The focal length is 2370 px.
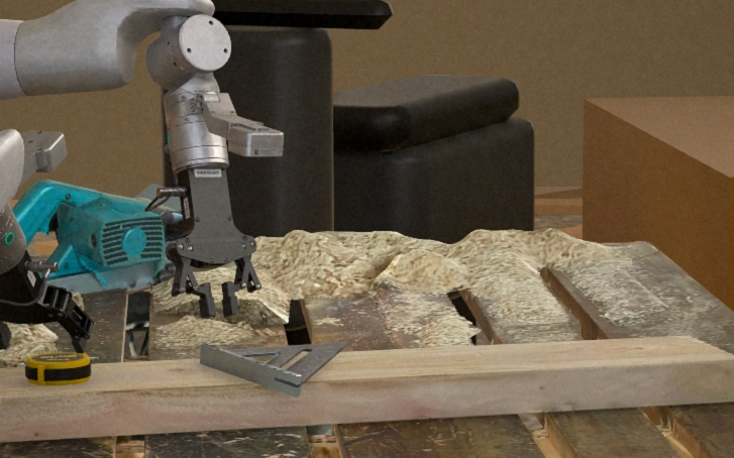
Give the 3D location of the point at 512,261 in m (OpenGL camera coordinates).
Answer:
(0.192, -0.043, -3.126)

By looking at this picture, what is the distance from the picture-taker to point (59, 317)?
2.171 meters

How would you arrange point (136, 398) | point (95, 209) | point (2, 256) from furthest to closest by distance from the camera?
point (95, 209)
point (136, 398)
point (2, 256)

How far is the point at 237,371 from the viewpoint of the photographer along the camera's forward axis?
2.349 m

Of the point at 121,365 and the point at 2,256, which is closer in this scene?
the point at 2,256

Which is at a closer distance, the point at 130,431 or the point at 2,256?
the point at 2,256

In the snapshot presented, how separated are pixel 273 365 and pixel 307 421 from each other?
0.066 m

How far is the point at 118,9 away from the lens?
2369 mm

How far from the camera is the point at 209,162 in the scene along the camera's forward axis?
7.676ft

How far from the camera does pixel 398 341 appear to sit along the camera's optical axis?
273.0 centimetres

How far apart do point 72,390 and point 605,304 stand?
866 mm

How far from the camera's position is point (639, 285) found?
119.52 inches

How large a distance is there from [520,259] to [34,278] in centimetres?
111.3

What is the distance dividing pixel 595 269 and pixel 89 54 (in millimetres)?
1007

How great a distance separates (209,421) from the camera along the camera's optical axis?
2.318 meters

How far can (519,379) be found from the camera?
7.794 ft

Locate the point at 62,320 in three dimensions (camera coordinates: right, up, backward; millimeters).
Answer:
(-281, -84, -2175)
